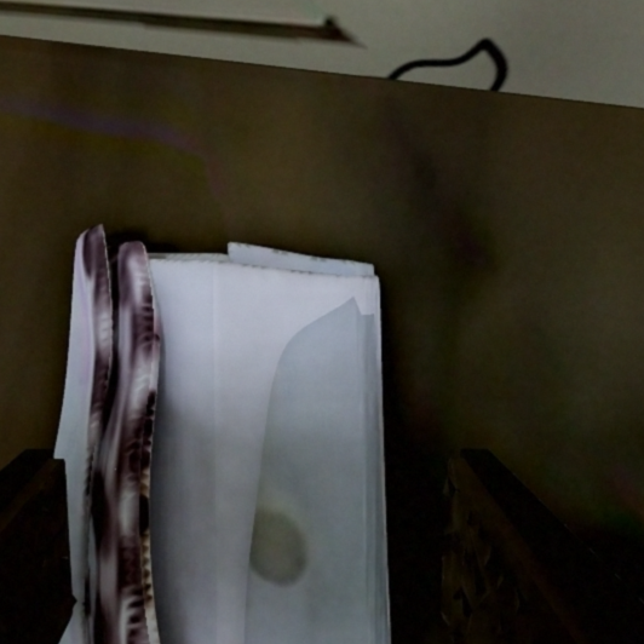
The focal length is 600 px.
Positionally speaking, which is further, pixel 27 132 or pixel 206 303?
pixel 27 132

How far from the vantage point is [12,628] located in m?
0.066

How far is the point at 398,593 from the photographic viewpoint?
13.0 cm

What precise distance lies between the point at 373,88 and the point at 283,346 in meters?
0.068

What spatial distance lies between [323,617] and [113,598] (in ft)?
0.126

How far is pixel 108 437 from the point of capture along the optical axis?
0.374 ft

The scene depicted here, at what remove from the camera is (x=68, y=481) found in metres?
0.114

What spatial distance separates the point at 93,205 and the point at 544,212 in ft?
0.348

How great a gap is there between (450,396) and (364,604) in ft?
0.150

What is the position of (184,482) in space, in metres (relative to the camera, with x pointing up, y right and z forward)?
(-0.032, -0.028, 0.119)

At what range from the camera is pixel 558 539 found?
0.215ft

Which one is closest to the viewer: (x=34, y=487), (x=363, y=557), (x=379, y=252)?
(x=34, y=487)

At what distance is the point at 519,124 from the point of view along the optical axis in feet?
0.457

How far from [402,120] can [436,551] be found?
0.317 feet

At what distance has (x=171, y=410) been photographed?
0.394 feet

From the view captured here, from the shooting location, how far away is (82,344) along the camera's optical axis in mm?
121

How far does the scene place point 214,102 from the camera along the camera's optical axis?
143mm

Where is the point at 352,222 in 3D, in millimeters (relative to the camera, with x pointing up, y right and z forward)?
(23, 7, 139)

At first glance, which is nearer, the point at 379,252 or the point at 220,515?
the point at 220,515

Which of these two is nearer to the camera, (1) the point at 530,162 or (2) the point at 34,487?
(2) the point at 34,487

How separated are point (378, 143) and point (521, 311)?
50 mm

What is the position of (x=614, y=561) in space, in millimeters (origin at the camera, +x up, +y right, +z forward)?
(-48, 59, 129)

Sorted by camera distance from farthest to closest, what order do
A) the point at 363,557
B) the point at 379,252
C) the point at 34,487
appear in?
the point at 379,252, the point at 363,557, the point at 34,487
